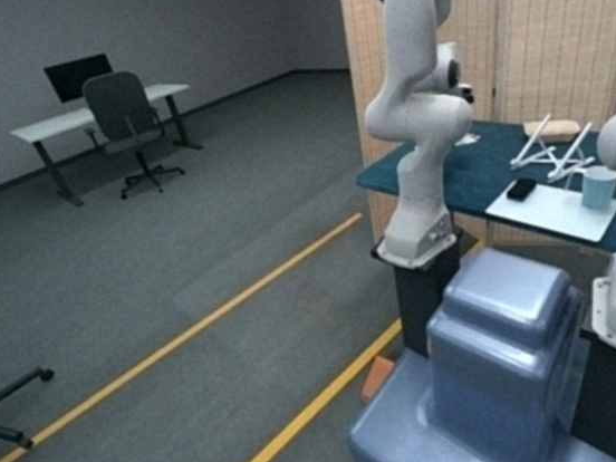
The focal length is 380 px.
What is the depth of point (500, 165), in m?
1.359
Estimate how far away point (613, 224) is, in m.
0.986
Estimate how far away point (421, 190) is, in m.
0.944
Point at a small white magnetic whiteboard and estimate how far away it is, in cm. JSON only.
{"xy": [562, 215], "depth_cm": 104.7}
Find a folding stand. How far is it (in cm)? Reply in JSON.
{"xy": [519, 163], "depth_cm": 132.4}
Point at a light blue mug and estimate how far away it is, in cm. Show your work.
Position in the image: (606, 182)
Endpoints: (584, 206), (596, 166)
Apparent size = sqrt((596 - 584)^2 + (206 - 166)^2) = 42 px
Real size ≈ 11.4 cm
Distance = focal length * real size / apparent size = 380 * 11.4 / 42 = 103.1 cm
